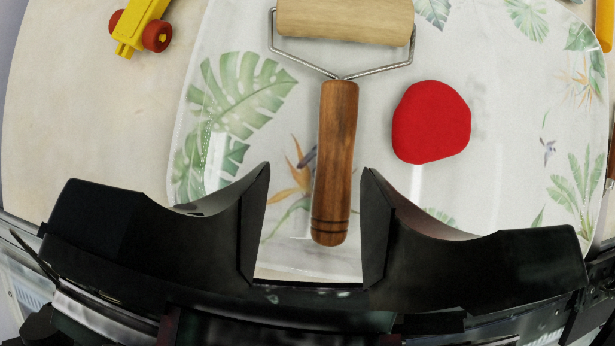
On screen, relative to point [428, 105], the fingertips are lower.
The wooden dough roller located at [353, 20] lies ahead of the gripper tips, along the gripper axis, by 0.095 m.
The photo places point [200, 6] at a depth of 0.214 m.
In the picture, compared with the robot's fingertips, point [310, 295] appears lower.
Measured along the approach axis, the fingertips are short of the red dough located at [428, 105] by 0.066 m.
